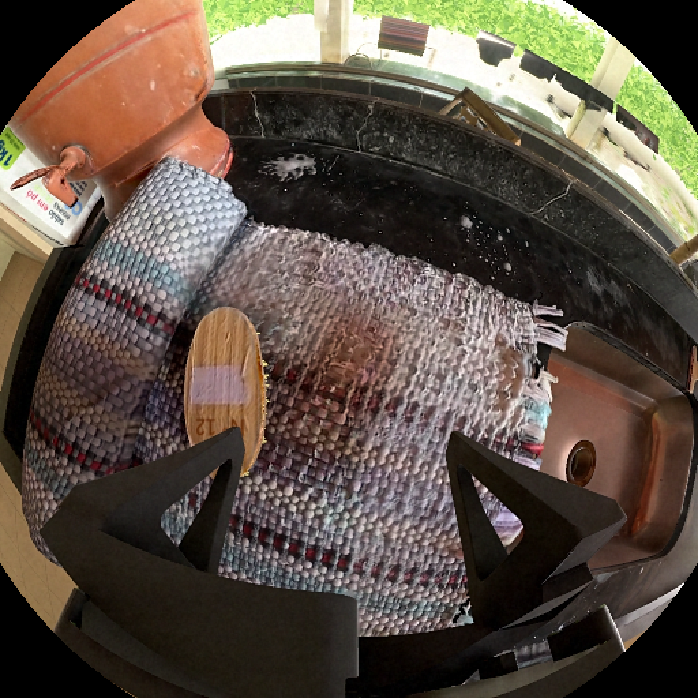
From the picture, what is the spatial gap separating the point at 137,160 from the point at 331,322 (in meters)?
0.26

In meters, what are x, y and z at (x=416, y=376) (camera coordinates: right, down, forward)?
(0.053, 0.022, 0.216)

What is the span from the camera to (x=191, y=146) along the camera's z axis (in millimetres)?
214

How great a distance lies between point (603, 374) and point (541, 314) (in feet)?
0.86

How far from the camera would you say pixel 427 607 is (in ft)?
0.54

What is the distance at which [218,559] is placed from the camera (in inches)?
3.06

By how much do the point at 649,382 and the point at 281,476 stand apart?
57.6cm

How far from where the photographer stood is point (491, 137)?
208mm

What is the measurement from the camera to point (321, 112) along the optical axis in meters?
0.24

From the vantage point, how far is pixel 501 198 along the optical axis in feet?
0.90

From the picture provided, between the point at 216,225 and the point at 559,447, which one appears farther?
the point at 559,447

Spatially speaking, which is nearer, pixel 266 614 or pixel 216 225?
pixel 266 614

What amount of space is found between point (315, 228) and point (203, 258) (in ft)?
0.36

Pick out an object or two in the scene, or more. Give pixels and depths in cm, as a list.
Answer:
- wooden oval scrub brush (218, 338): 18.9 cm

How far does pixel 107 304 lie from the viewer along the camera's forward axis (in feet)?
0.57

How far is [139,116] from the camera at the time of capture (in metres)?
0.13

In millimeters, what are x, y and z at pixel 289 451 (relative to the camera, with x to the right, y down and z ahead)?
(-45, 77, 199)

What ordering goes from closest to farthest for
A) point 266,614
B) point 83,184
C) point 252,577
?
1. point 266,614
2. point 252,577
3. point 83,184
